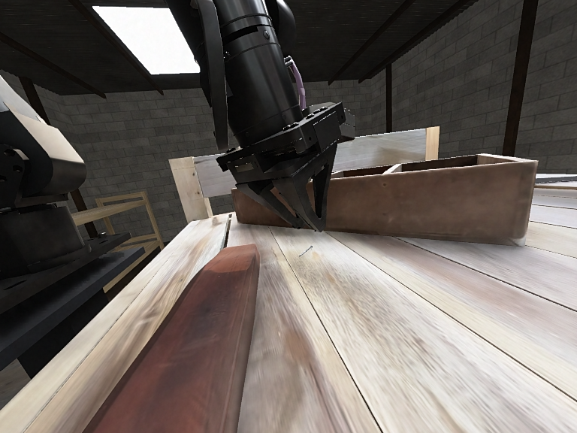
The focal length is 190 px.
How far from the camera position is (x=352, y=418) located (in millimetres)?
72

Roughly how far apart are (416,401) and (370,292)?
0.065m

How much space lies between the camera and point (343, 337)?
105 mm

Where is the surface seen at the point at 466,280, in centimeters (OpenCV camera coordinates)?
(12.8, 4.6, 13.4)

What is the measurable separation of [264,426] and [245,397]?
0.015 metres

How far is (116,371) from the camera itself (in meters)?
0.105

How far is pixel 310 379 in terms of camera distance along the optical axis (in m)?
0.087

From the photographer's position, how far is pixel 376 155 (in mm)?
564

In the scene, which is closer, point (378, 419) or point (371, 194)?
point (378, 419)

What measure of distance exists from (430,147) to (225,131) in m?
0.730

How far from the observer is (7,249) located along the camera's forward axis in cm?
17.5

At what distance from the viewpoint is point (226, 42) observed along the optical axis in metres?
0.111

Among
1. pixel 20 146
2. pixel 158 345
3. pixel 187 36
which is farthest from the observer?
pixel 20 146

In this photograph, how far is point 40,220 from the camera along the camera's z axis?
187 mm

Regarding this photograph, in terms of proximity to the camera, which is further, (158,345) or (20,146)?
(20,146)

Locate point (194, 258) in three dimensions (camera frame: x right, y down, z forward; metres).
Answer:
(-0.121, 0.055, 0.242)

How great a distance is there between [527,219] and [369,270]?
0.138 m
